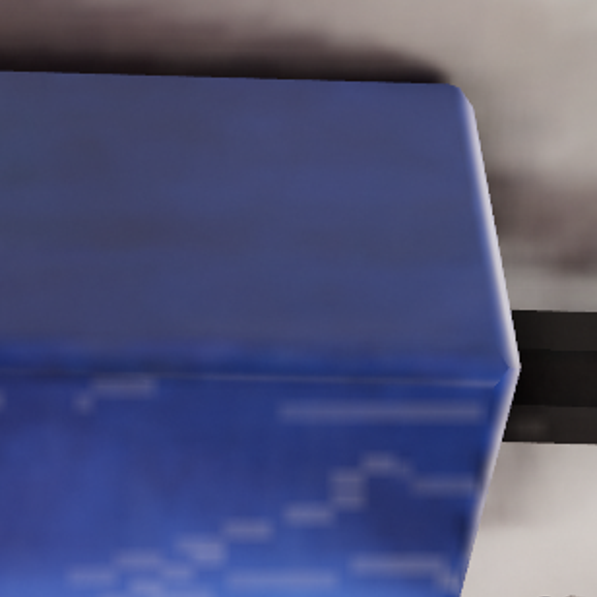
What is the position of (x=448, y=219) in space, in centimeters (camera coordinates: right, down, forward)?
(0.7, -0.4, 7.9)

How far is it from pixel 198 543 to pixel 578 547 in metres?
0.043

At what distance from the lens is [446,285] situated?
75 mm

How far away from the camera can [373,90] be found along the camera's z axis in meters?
0.086

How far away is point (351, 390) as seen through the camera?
2.86 inches

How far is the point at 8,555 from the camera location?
0.263 ft

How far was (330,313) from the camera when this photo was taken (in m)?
0.074

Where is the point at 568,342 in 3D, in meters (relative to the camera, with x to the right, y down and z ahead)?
(0.014, 0.002, 0.086)

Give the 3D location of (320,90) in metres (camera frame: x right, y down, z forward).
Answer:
(0.001, -0.011, 0.086)

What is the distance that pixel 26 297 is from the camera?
0.239 ft

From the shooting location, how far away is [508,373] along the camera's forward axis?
2.89 inches

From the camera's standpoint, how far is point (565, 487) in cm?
11.1

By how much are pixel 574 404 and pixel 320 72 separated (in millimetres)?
22

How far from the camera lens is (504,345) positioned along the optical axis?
7.4 cm
